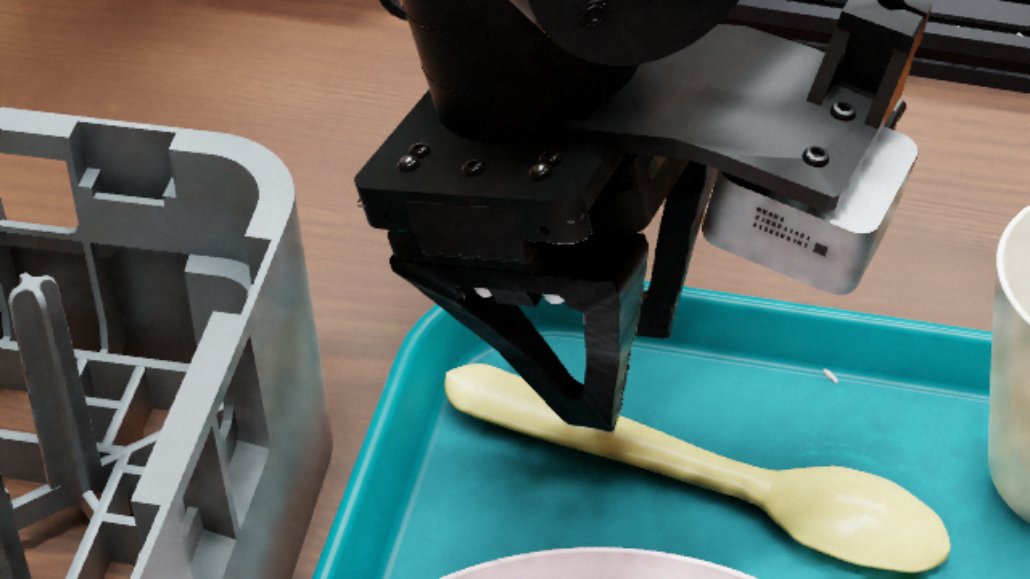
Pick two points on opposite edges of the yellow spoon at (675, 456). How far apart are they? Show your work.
Actual size ~ 16.0 cm
Opposite edges: (445, 380), (949, 547)
Size in the image = sqrt((949 - 445)**2 + (547 - 380)**2) = 531 px
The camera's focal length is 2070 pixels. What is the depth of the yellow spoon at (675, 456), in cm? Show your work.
Distance from the camera = focal length * actual size / size in the image = 2070 * 16.0 / 531 = 62.4 cm
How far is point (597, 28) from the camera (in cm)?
43.3
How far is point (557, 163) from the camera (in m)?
0.514
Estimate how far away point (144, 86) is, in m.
0.773
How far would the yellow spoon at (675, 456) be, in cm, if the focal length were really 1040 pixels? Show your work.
Distance from the camera = focal length * actual size / size in the image = 1040 * 16.0 / 531 = 31.3 cm
